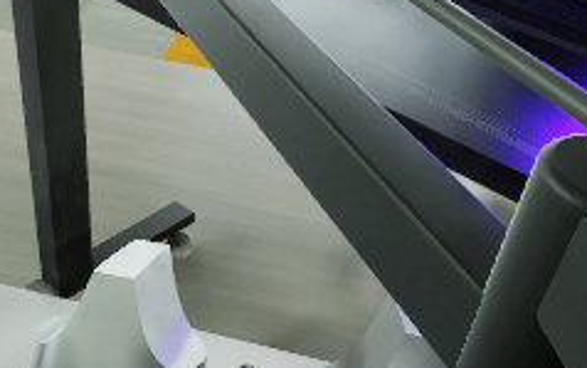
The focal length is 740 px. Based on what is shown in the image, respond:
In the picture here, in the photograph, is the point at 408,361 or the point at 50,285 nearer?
the point at 408,361

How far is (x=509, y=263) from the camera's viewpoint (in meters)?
0.11

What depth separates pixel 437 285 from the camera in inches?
5.33

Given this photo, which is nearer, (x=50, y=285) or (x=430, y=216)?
(x=430, y=216)

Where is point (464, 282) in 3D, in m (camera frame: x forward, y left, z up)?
(0.128, -0.029, -0.017)

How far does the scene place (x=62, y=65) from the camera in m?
1.05

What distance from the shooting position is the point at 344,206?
6.36 inches

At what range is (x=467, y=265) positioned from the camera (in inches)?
5.09

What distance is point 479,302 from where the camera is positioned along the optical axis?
4.94 inches

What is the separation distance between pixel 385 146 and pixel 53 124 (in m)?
1.00

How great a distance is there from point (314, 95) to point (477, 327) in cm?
6.9

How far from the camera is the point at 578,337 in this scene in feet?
0.33

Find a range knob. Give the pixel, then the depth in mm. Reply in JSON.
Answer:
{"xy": [141, 361], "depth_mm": 180}

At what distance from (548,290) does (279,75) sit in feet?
0.30

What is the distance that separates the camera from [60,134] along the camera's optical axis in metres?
1.10

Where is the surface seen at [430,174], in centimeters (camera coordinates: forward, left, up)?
(15.1, -2.7, 0.2)

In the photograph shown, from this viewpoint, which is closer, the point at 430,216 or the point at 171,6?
the point at 430,216

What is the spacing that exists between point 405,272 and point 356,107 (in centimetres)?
4.3
